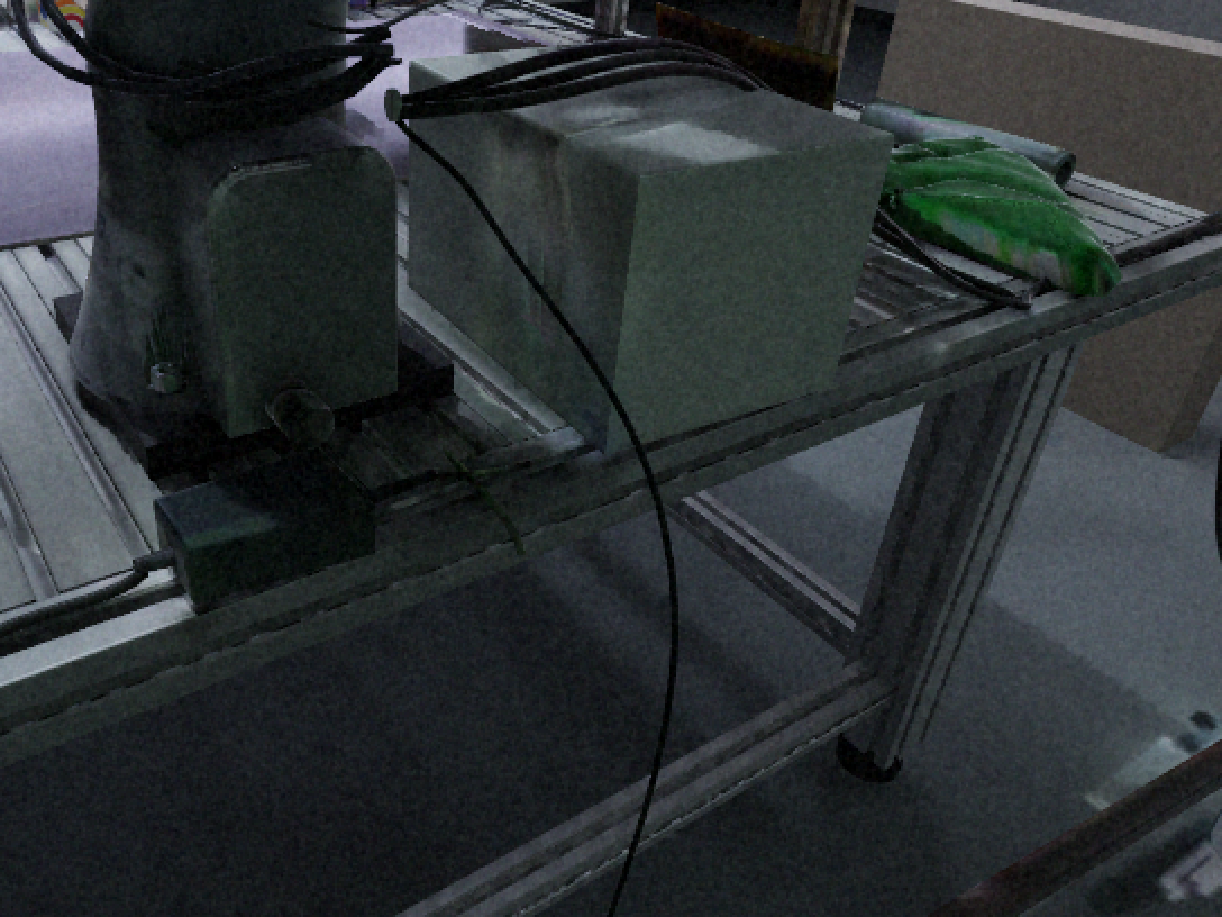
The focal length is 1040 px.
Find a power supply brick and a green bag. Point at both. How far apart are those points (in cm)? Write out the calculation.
Power supply brick: at (221, 524), depth ≈ 45.3 cm
Green bag: at (996, 203), depth ≈ 78.3 cm
Difference in the image plane ≈ 54.6 cm
Depth difference = 78.3 − 45.3 = 33.0 cm
Total distance = √(difference in the image plane² + depth difference²) = √(54.6² + 33.0²) = 63.8 cm
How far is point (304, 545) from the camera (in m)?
0.465
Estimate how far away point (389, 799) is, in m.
1.251
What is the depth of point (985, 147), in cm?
93.0
